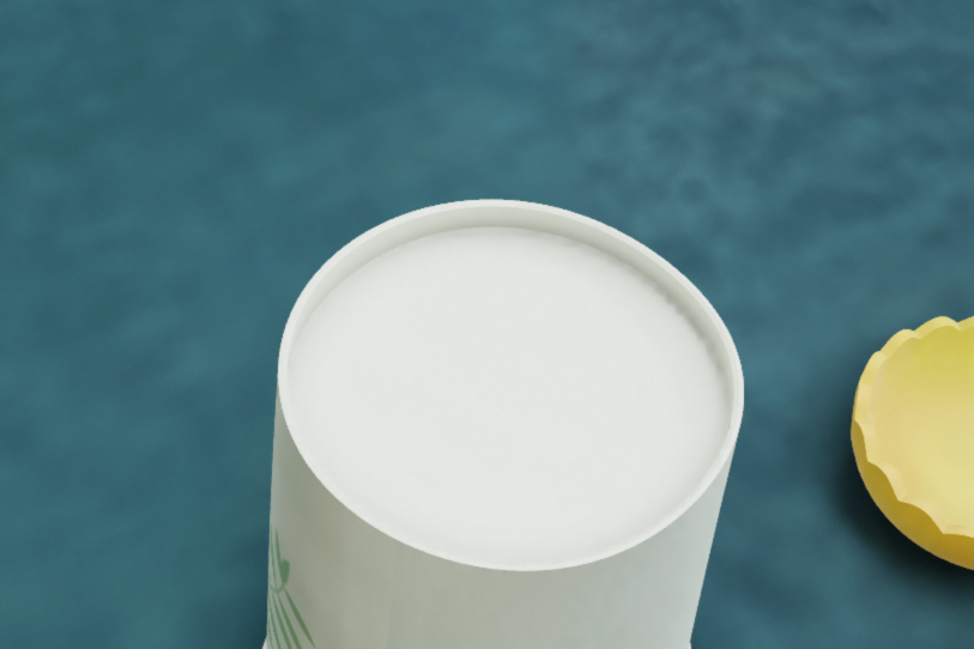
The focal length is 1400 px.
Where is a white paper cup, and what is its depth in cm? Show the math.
Position in the image: (453, 489)
Edges: (272, 479), (717, 520)
Size in pixels = √((717 − 272)² + (520 − 479)²) = 447 px
Real size ≈ 5.1 cm
Depth = focal length × real size ÷ size in pixels = 1400 × 5.1 ÷ 447 = 16.0 cm
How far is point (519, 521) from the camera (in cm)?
15.1
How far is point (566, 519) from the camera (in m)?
0.15
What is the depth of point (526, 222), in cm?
17.6
